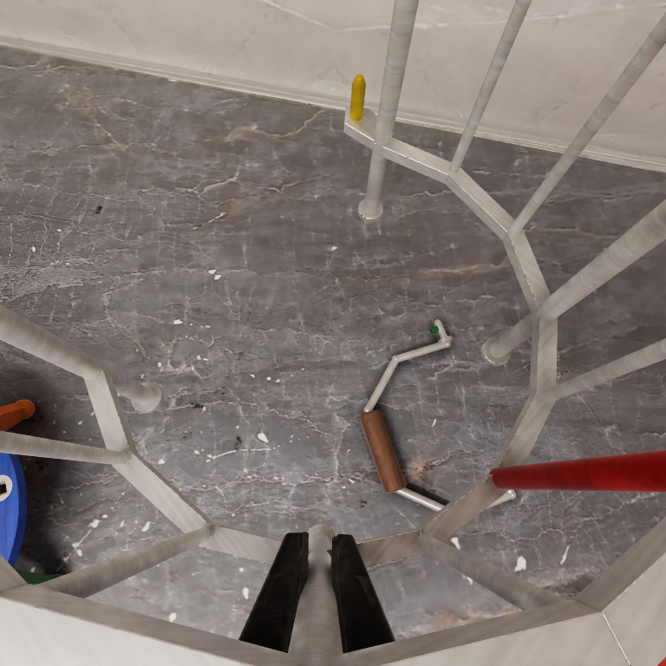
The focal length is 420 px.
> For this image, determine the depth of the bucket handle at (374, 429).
Looks like 31.8 centimeters.
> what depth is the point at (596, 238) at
The camera is 40.0 centimeters from the point at (596, 238).
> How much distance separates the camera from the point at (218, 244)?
It's about 38.7 centimeters away.
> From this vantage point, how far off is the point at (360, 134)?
I'd estimate 16.3 centimeters.
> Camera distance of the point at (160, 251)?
Roughly 38.4 centimeters from the viewpoint.
